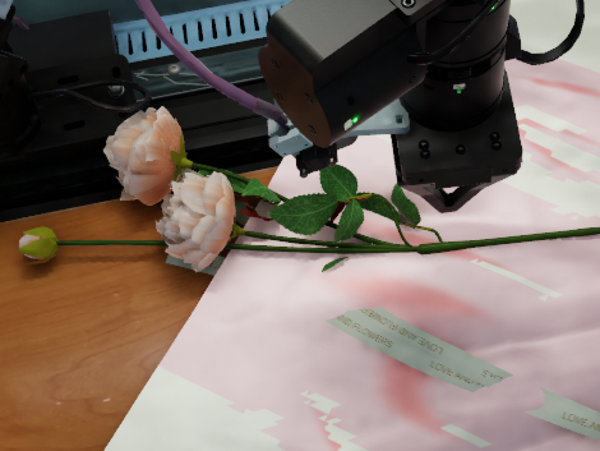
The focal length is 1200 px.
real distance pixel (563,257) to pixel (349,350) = 158 millimeters
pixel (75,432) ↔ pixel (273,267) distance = 170 millimeters
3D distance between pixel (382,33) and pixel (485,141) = 124 millimeters
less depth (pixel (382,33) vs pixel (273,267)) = pixel (382,33)
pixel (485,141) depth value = 643 millimeters
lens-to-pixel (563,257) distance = 800 millimeters
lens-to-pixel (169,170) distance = 830 millimeters
